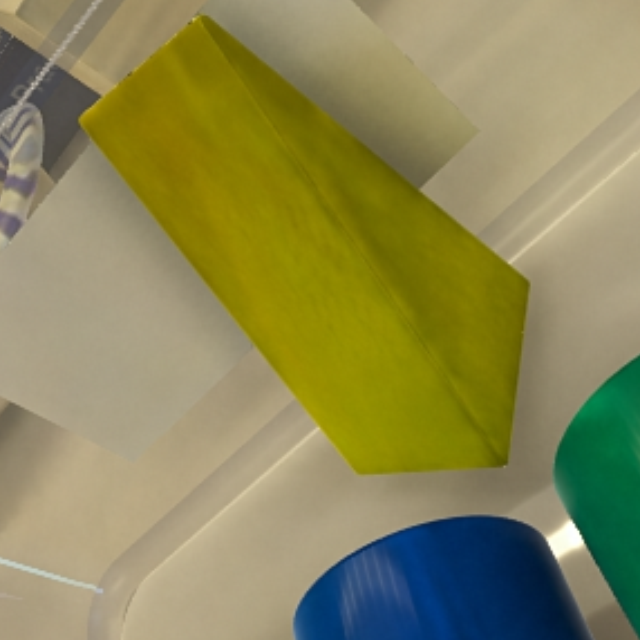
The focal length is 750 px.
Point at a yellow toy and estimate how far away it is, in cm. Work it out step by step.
Location: (363, 325)
Endpoints: (170, 38), (507, 459)
Size in the image = sqrt((507 - 170)^2 + (459 - 38)^2) = 539 px
True size ≈ 6.4 cm
Distance from the camera = focal length * true size / size in the image = 750 * 6.4 / 539 = 8.9 cm
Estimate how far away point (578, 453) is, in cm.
6.6
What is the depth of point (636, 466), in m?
0.060
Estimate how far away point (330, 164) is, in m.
0.084
